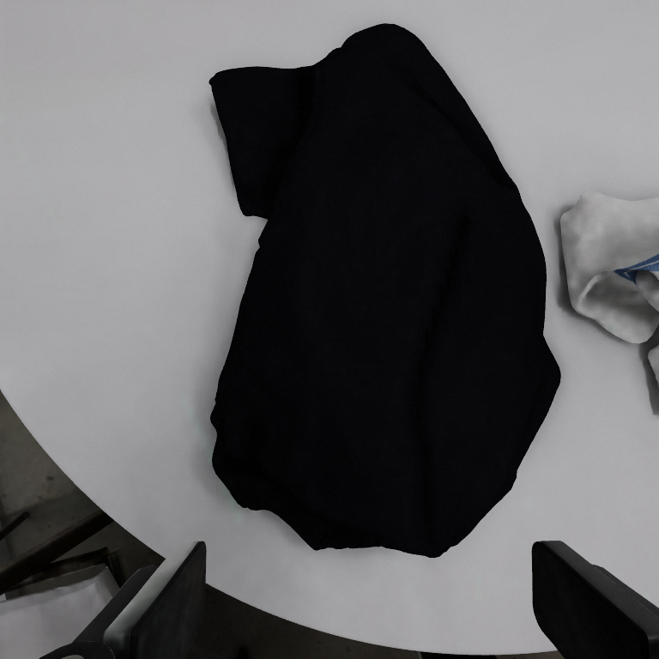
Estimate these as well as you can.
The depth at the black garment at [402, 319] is 24.9 centimeters.
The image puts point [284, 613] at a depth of 30.3 centimeters.
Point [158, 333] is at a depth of 31.1 centimeters.
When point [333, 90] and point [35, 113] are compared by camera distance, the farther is point [35, 113].
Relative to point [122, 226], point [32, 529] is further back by 70.0 centimeters.
